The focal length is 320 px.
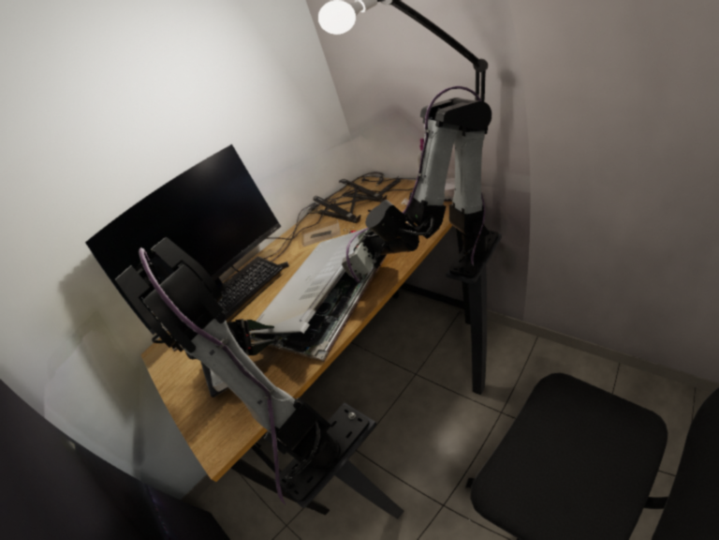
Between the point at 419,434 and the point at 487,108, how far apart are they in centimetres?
119.3

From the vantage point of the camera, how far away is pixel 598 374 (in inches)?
43.67

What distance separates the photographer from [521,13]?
62.6 cm

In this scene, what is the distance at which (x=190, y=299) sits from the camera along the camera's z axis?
1.060 ft

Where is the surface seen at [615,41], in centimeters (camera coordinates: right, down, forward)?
(67.1, -59.7, 50.5)

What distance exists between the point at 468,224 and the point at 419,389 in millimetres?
911

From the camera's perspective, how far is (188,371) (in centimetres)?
78.2

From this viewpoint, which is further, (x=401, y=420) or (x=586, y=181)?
(x=401, y=420)

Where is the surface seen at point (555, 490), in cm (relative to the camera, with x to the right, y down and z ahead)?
(45.4, 51.0, 53.0)

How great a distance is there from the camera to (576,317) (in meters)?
1.166

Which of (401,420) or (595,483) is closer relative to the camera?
(595,483)

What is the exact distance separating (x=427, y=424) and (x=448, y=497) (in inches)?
13.24

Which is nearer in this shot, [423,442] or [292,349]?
[292,349]

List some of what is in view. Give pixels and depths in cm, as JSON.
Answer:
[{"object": "clear plastic packaging", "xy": [335, 227], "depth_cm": 115.9}, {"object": "black keyboard", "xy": [251, 286], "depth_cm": 96.8}]

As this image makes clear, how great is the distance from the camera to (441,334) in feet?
5.195

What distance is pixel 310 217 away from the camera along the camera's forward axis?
1291mm

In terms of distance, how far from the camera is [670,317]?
2.680ft

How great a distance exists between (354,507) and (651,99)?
167.1cm
